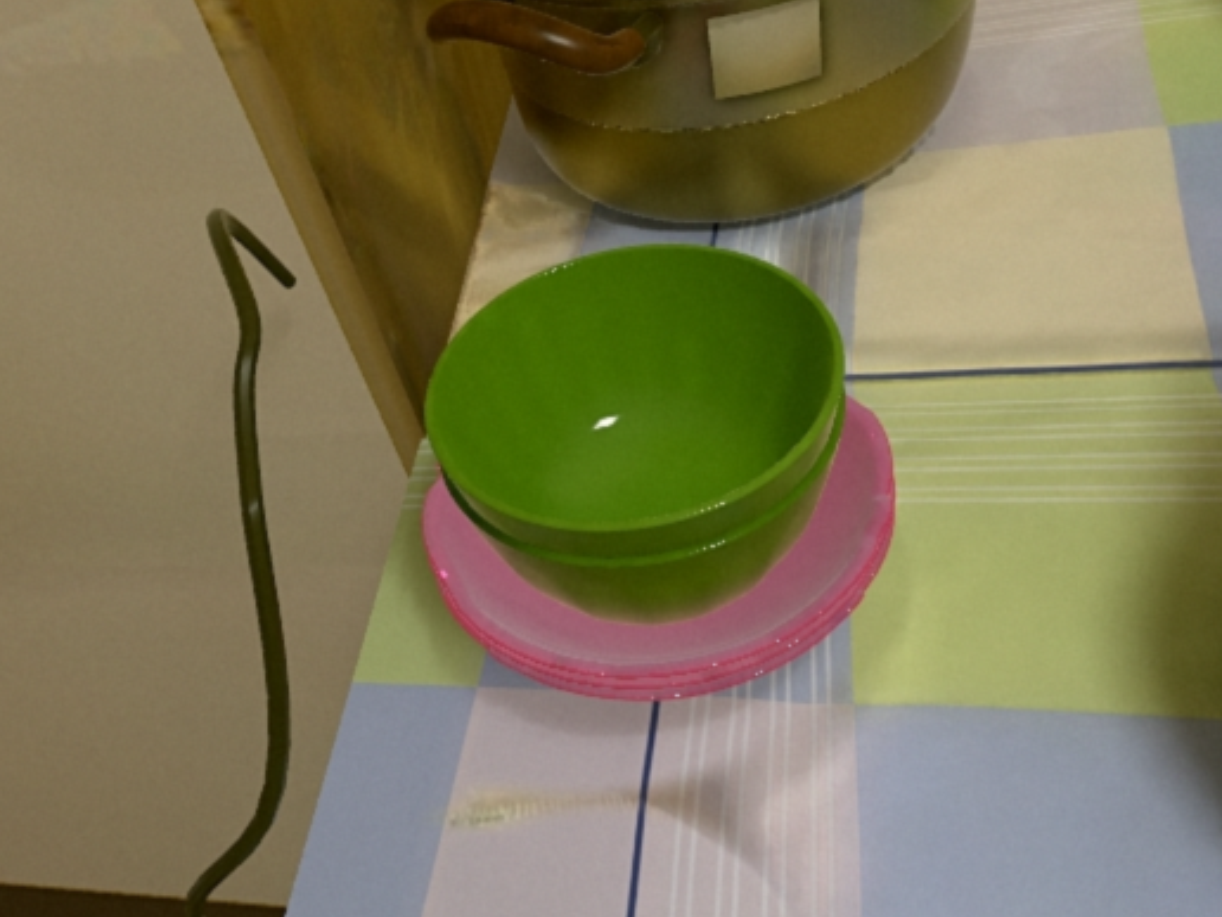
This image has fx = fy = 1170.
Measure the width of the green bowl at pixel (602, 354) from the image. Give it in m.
0.149
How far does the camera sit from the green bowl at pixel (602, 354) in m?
0.490
